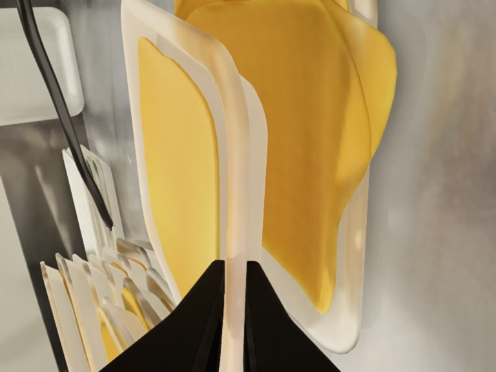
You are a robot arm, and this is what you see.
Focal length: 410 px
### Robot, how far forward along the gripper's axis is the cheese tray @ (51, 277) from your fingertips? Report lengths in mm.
Around 159 mm.

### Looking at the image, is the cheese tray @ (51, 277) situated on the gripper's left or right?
Left.

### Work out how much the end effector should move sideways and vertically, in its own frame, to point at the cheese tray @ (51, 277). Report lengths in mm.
156 mm left; 146 mm down.

